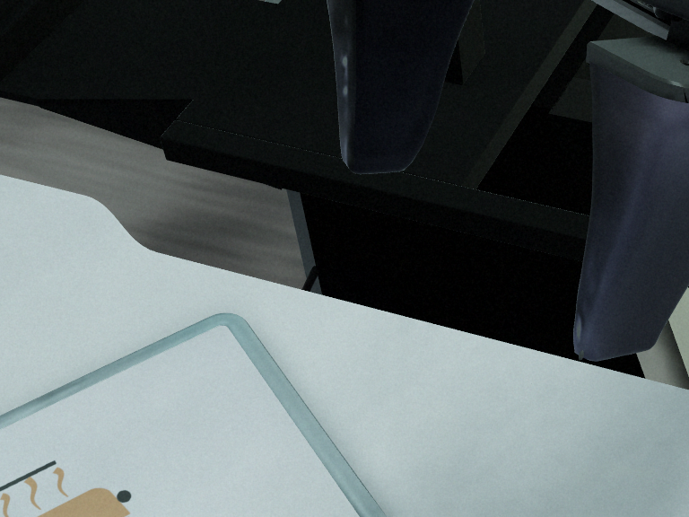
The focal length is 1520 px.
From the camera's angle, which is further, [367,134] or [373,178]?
[373,178]

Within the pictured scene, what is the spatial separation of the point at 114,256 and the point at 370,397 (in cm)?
16.3

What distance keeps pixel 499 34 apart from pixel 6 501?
0.373 m

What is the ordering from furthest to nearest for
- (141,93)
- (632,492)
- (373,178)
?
(141,93), (373,178), (632,492)

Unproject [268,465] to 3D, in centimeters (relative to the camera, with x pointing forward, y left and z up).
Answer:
(61.7, 3.1, -8.4)

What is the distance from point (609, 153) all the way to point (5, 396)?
0.446 m

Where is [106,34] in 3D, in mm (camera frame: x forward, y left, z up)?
(882, 137, 129)

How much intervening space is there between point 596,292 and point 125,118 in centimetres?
57.2

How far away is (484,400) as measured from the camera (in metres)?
0.640

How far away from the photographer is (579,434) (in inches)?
24.39

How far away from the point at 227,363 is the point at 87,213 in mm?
148

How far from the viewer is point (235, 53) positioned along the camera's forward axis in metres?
0.850

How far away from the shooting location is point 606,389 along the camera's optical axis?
0.635 meters

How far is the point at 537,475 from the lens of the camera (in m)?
0.608

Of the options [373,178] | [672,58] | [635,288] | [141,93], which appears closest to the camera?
[672,58]

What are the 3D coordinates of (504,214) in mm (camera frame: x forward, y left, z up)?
(722, -76, 21)

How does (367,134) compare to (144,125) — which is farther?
(144,125)

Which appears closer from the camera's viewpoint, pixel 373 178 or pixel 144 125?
pixel 373 178

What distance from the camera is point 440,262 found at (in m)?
0.929

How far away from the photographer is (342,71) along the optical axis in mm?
368

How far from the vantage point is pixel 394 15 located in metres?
0.361

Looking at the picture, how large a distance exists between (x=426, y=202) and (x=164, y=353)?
0.152 m

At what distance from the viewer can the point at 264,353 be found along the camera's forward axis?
0.664 meters
